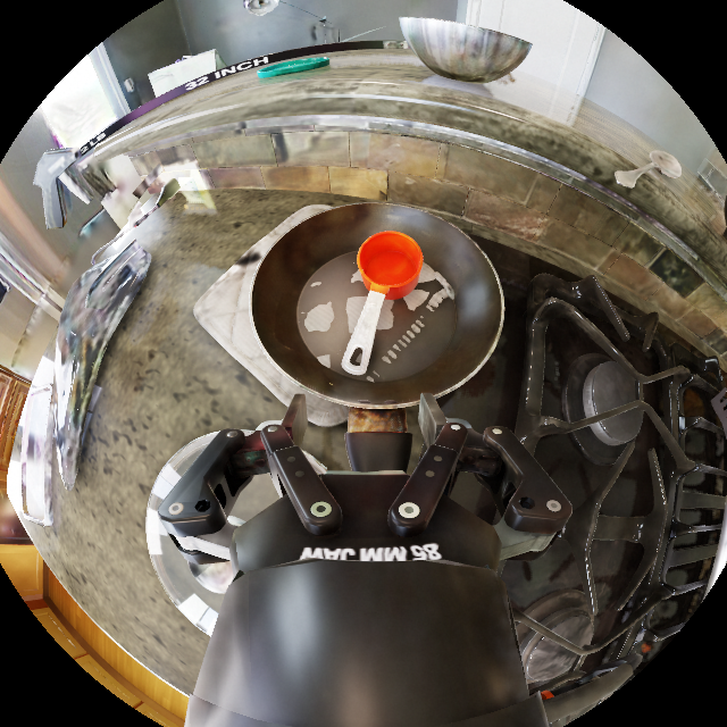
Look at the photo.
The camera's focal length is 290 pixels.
1. Give me the fingertip distance to the measuring cup near (387, 273).
a) 8.6 inches
b) 5.1 inches
b
2. Tell me whether the jaws would still fall short of the shiny crumpled bag near (78, 334) once pushed 1.4 inches along their axis.
a) No
b) Yes
b
3. Is the separation between the stovetop grate near (584, 293) and the tool tip below 7 inches?
a) No
b) Yes
a
4. Determine the lateral and vertical displacement of the end effector required to align it with the shiny crumpled bag near (78, 334) in the end effector's frame.
a) right 13.9 inches, down 1.5 inches
b) left 13.9 inches, down 1.5 inches
c) right 13.9 inches, up 1.5 inches
d) left 13.9 inches, up 1.5 inches
d
5. Is pixel (280, 332) higher or lower than the gripper's aim point in the wrist camera, and by what distance?
a) down 1.2 inches
b) up 1.2 inches
b
6. distance gripper fingertips→the steel mixing bowl near (460, 61)?
a) 11.2 inches
b) 7.3 inches
a
7. To grab pixel (345, 157), do I steer left or right?
a) left
b) right
a
8. Where is the frying pan near (474, 310) left-right relative to the gripper fingers, and how far?
a) right 3.7 inches
b) left 3.7 inches
a
